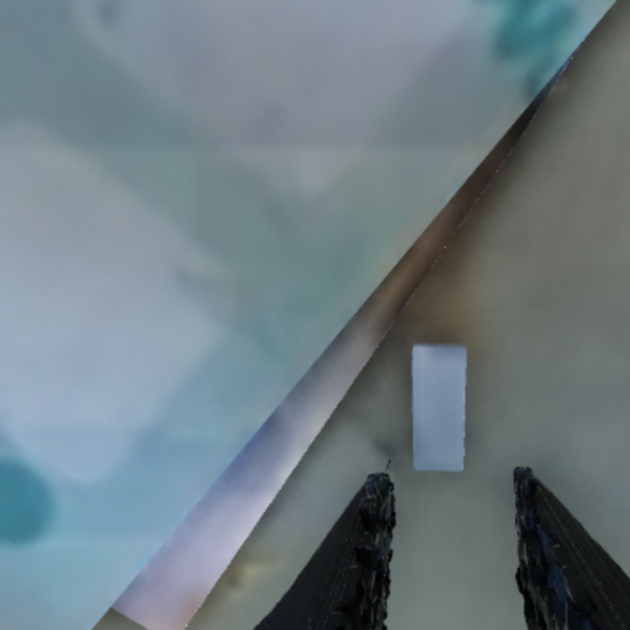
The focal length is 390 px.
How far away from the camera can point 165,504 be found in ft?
0.377

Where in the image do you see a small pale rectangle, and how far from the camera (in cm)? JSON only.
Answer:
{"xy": [445, 429], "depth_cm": 10.0}

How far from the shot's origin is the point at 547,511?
2.78 inches

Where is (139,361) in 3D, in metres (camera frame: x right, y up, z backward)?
(-0.032, -0.005, -0.102)

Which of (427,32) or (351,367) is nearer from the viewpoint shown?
(427,32)

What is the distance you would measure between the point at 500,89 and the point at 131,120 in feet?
0.237

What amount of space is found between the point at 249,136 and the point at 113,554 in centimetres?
9.7

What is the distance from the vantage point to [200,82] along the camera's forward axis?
7.3 centimetres

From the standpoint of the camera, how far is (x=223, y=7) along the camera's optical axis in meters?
0.066

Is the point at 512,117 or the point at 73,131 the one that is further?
the point at 73,131

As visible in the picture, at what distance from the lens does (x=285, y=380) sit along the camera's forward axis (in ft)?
0.311

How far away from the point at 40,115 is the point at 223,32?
40mm

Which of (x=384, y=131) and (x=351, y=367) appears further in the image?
(x=351, y=367)

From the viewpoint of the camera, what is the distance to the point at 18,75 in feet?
0.274

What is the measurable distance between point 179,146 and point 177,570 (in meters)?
0.102

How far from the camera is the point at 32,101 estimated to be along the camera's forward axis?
85 millimetres

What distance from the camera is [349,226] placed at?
0.076m

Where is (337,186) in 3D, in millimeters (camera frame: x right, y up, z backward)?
(4, 26, -74)
